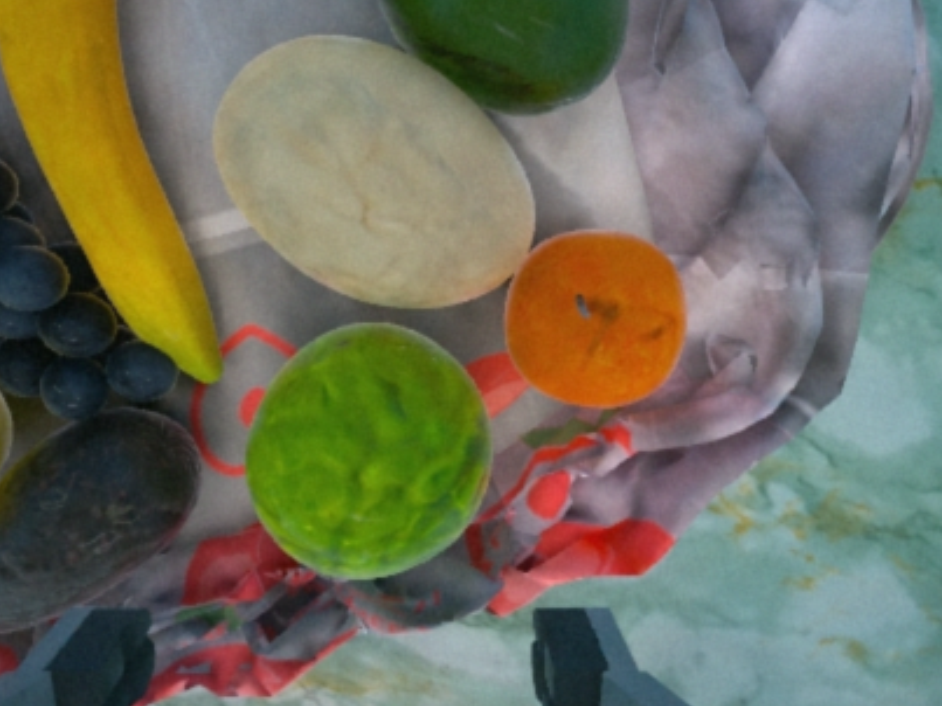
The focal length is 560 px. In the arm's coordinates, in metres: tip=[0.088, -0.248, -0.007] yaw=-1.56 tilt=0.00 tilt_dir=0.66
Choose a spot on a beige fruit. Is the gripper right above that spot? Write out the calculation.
Beige fruit: pixel (403, 155)
Where the gripper would land: (355, 559)
Gap right in the image ≈ 0.011 m
Gap up in the image ≈ 0.096 m
Image right, in the arm's axes = (cos(yaw), sin(yaw)) = (cos(-1.56), sin(-1.56)) = (0.011, -1.000)
Image up, in the arm's axes = (-sin(yaw), cos(yaw)) = (1.000, 0.011)
Move = gap right × image right + gap up × image up = 0.011 × (0.011, -1.000) + 0.096 × (1.000, 0.011) = (0.096, -0.010) m
Goal = tip + move = (0.088, -0.248) + (0.096, -0.010) = (0.184, -0.258) m
Length of the move = √(0.096² + (-0.010)²) = 0.097 m
Lined up (within 0.02 m)? 0.097 ≥ 0.02, so no
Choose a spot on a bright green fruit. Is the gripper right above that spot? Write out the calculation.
Bright green fruit: pixel (396, 414)
Where the gripper would land: (355, 559)
Gap right in the image ≈ 0.009 m
Gap up in the image ≈ 0.036 m
Image right, in the arm's axes = (cos(yaw), sin(yaw)) = (cos(-1.56), sin(-1.56)) = (0.011, -1.000)
Image up, in the arm's axes = (-sin(yaw), cos(yaw)) = (1.000, 0.011)
Move = gap right × image right + gap up × image up = 0.009 × (0.011, -1.000) + 0.036 × (1.000, 0.011) = (0.036, -0.009) m
Goal = tip + move = (0.088, -0.248) + (0.036, -0.009) = (0.124, -0.257) m
Length of the move = √(0.036² + (-0.009)²) = 0.037 m
Lined up (within 0.02 m)? 0.037 ≥ 0.02, so no
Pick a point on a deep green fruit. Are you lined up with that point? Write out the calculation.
Deep green fruit: pixel (468, 1)
Where the gripper would land: (355, 559)
Gap right in the image ≈ 0.025 m
Gap up in the image ≈ 0.129 m
Image right, in the arm's axes = (cos(yaw), sin(yaw)) = (cos(-1.56), sin(-1.56)) = (0.011, -1.000)
Image up, in the arm's axes = (-sin(yaw), cos(yaw)) = (1.000, 0.011)
Move = gap right × image right + gap up × image up = 0.025 × (0.011, -1.000) + 0.129 × (1.000, 0.011) = (0.129, -0.024) m
Goal = tip + move = (0.088, -0.248) + (0.129, -0.024) = (0.217, -0.272) m
Length of the move = √(0.129² + (-0.024)²) = 0.131 m
Lined up (within 0.02 m)? 0.131 ≥ 0.02, so no
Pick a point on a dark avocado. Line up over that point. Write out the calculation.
Dark avocado: pixel (80, 482)
Where the gripper would land: (355, 559)
Gap right in the image ≈ -0.077 m
Gap up in the image ≈ 0.011 m
Image right, in the arm's axes = (cos(yaw), sin(yaw)) = (cos(-1.56), sin(-1.56)) = (0.011, -1.000)
Image up, in the arm's axes = (-sin(yaw), cos(yaw)) = (1.000, 0.011)
Move = gap right × image right + gap up × image up = -0.077 × (0.011, -1.000) + 0.011 × (1.000, 0.011) = (0.010, 0.077) m
Goal = tip + move = (0.088, -0.248) + (0.010, 0.077) = (0.098, -0.171) m
Length of the move = √(0.010² + 0.077²) = 0.078 m
Lined up already (within 0.02 m)? 0.078 ≥ 0.02, so no
